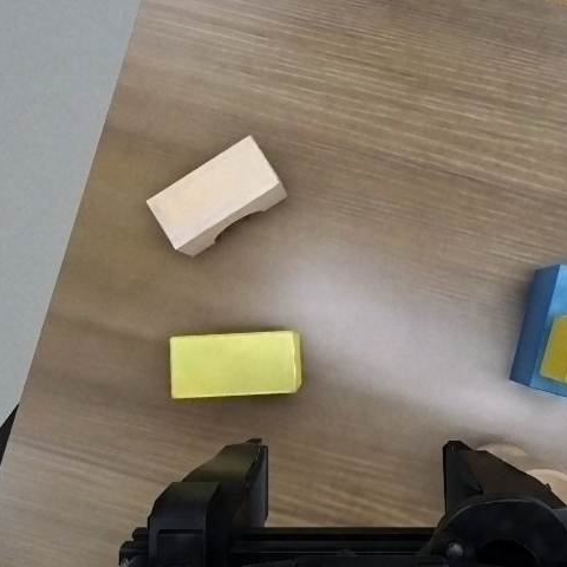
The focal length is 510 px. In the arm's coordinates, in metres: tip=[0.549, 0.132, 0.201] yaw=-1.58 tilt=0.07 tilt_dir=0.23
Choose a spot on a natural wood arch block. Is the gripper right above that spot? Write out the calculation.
Natural wood arch block: at (253, 187)
Spot straight below the gripper: (350, 410)
Offset right in the image ≈ -0.047 m
Offset up in the image ≈ 0.114 m
Image right, in the arm's axes = (cos(yaw), sin(yaw)) = (cos(-1.58), sin(-1.58)) = (-0.009, -1.000)
Image up, in the arm's axes = (-sin(yaw), cos(yaw)) = (1.000, -0.009)
Move = offset right * image right + offset up * image up = -0.047 * (-0.009, -1.000) + 0.114 * (1.000, -0.009) = (0.114, 0.046) m
Goal = tip + move = (0.549, 0.132) + (0.114, 0.046) = (0.663, 0.178) m
Distance to move = sqrt(0.114^2 + 0.046^2) = 0.123 m
Lined up (within 0.02 m)? 0.123 >= 0.02, so no
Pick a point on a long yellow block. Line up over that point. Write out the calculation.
Long yellow block: at (239, 376)
Spot straight below the gripper: (350, 410)
Offset right in the image ≈ -0.053 m
Offset up in the image ≈ 0.022 m
Image right, in the arm's axes = (cos(yaw), sin(yaw)) = (cos(-1.58), sin(-1.58)) = (-0.009, -1.000)
Image up, in the arm's axes = (-sin(yaw), cos(yaw)) = (1.000, -0.009)
Move = offset right * image right + offset up * image up = -0.053 * (-0.009, -1.000) + 0.022 * (1.000, -0.009) = (0.022, 0.053) m
Goal = tip + move = (0.549, 0.132) + (0.022, 0.053) = (0.571, 0.185) m
Distance to move = sqrt(0.022^2 + 0.053^2) = 0.057 m
Lined up before the move (within 0.02 m)? 0.057 >= 0.02, so no
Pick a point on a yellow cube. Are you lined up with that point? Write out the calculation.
Yellow cube: at (561, 341)
Spot straight below the gripper: (350, 410)
Offset right in the image ≈ 0.094 m
Offset up in the image ≈ 0.039 m
Image right, in the arm's axes = (cos(yaw), sin(yaw)) = (cos(-1.58), sin(-1.58)) = (-0.009, -1.000)
Image up, in the arm's axes = (-sin(yaw), cos(yaw)) = (1.000, -0.009)
Move = offset right * image right + offset up * image up = 0.094 * (-0.009, -1.000) + 0.039 * (1.000, -0.009) = (0.038, -0.094) m
Goal = tip + move = (0.549, 0.132) + (0.038, -0.094) = (0.587, 0.038) m
Distance to move = sqrt(0.038^2 + (-0.094)^2) = 0.101 m
Lined up (within 0.02 m)? 0.101 >= 0.02, so no
